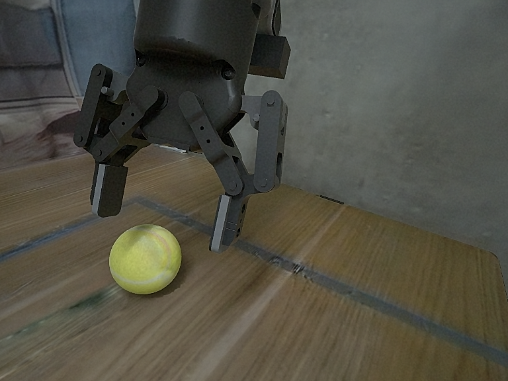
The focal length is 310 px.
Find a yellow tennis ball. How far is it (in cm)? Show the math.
Position in the image: (137, 251)
Edges: (121, 234), (169, 283)
Span in the image = sqrt((169 - 121)**2 + (283 - 234)**2) = 69 px
Actual span ~ 6.3 cm
Distance from the camera = focal length * actual span / span in the image = 310 * 6.3 / 69 = 28.3 cm
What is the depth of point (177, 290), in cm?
31.2
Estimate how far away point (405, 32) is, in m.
0.424
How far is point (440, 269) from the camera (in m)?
0.389
